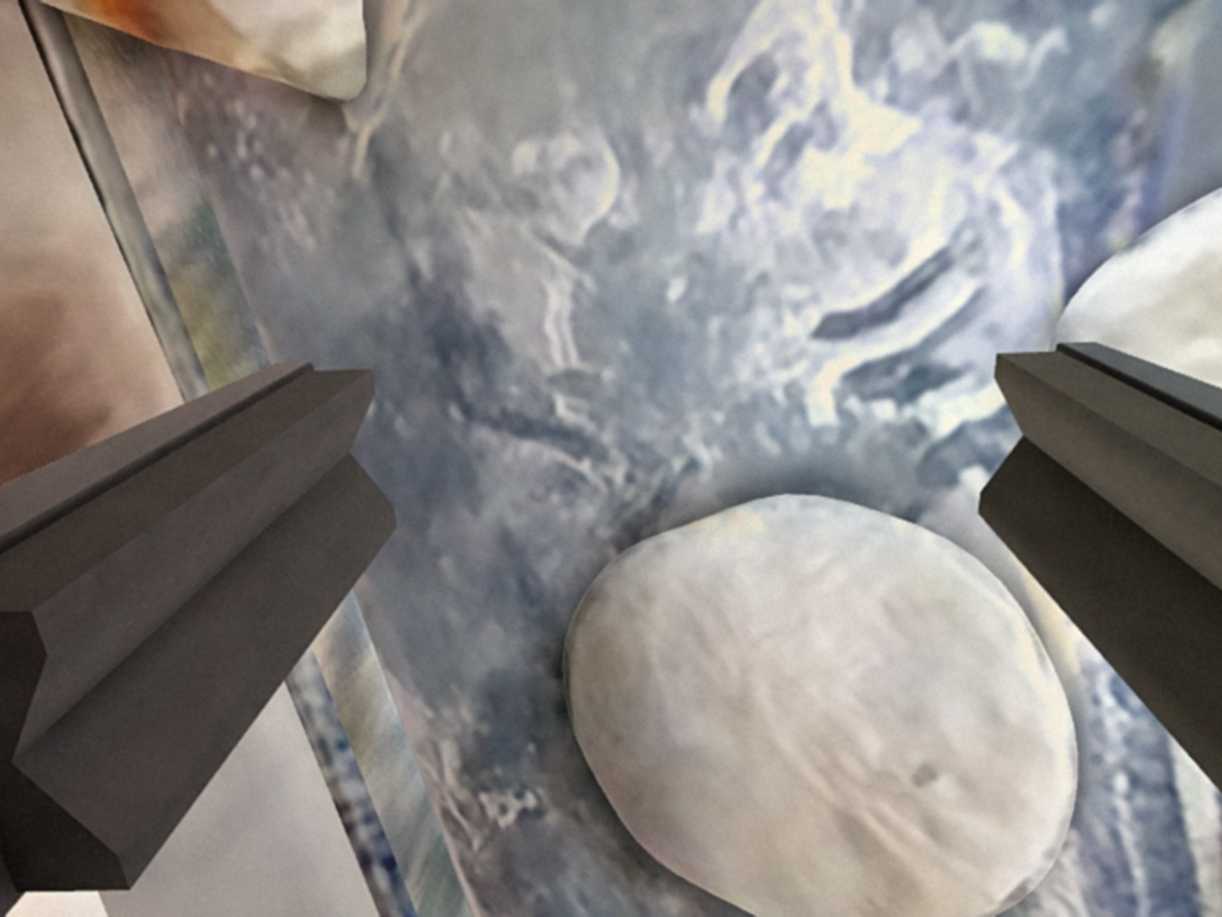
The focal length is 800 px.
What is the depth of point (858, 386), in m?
0.225
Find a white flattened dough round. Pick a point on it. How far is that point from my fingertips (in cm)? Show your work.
Where the fingertips would meet: at (683, 414), depth: about 11.1 cm
White flattened dough round: at (936, 779), depth: about 22.4 cm
Forward = object depth - fingertip depth = 22.4 - 11.1 = 11.3 cm
Right of the fingertips: about 7.3 cm
Down from the fingertips: about 9.5 cm
Total distance = sqrt(forward^2 + right^2 + down^2) = sqrt(11.3^2 + 7.3^2 + 9.5^2) = 16.5 cm
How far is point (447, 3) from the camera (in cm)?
24.1
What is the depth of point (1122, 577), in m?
0.074
